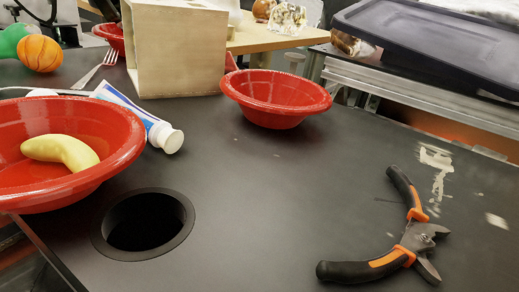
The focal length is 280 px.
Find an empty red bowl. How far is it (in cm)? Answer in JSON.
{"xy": [293, 97], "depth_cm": 49.8}
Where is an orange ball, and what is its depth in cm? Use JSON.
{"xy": [35, 45], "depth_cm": 45.2}
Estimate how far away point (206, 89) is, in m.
0.50
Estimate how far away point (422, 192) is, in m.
0.34
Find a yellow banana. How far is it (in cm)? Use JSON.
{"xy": [77, 157], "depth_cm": 26.4}
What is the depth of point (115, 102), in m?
0.36
